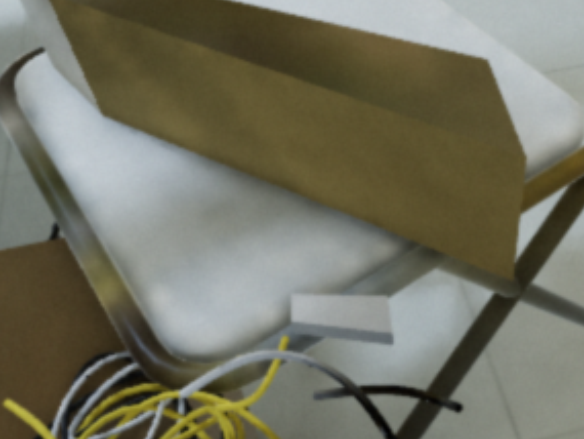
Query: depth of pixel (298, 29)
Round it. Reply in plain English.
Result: From the viewpoint of this photo, pixel (298, 29) is 50 centimeters away.
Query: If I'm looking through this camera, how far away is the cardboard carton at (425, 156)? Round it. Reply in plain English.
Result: Along the camera's viewing axis, the cardboard carton at (425, 156) is 45 centimeters out.
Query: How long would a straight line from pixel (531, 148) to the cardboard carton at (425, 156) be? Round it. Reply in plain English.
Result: As the crow flies, pixel (531, 148) to the cardboard carton at (425, 156) is 16 centimeters.
